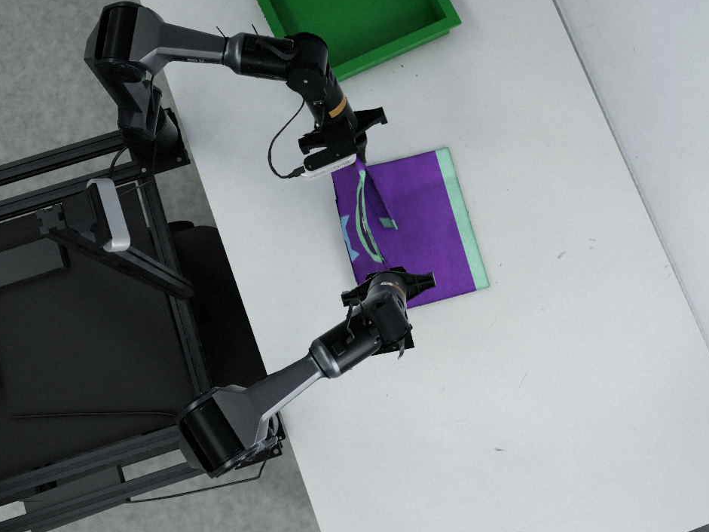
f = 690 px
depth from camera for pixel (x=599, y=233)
1.34 m
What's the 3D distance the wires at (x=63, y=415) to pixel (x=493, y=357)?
0.83 m
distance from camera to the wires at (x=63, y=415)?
1.32 m
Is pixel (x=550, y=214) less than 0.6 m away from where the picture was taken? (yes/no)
no
